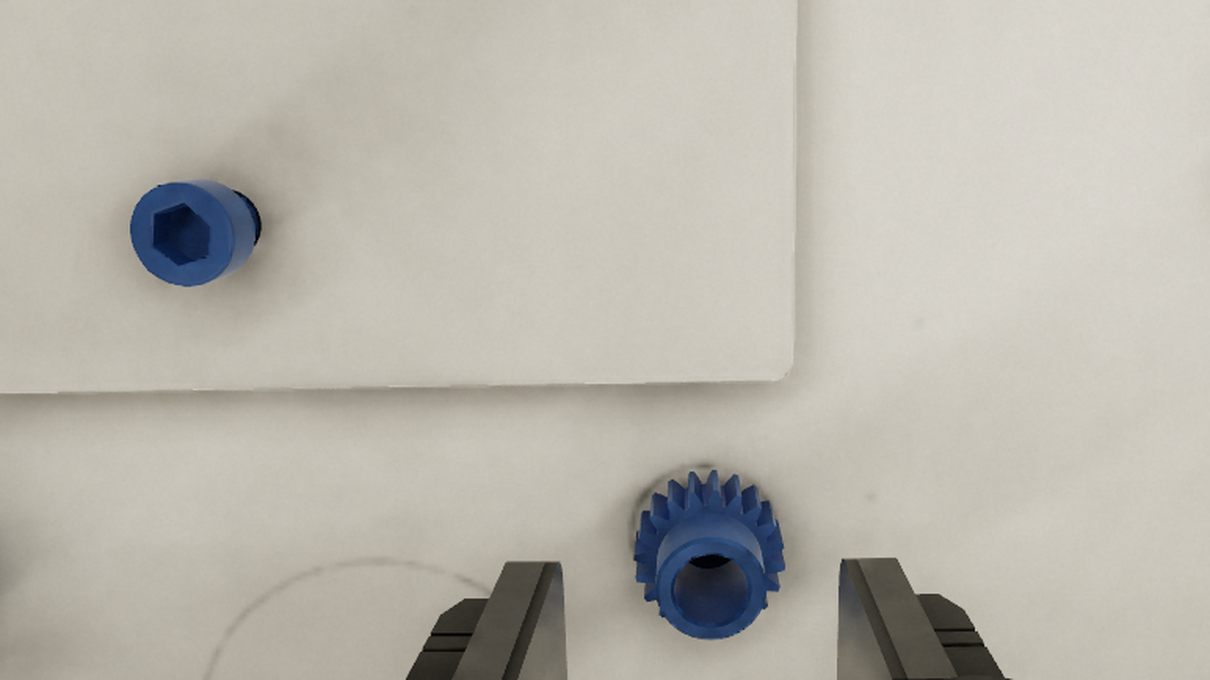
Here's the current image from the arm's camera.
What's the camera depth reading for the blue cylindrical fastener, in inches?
About 5.7 in.
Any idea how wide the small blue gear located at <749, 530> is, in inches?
About 0.8 in.
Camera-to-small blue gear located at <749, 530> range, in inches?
About 6.9 in.
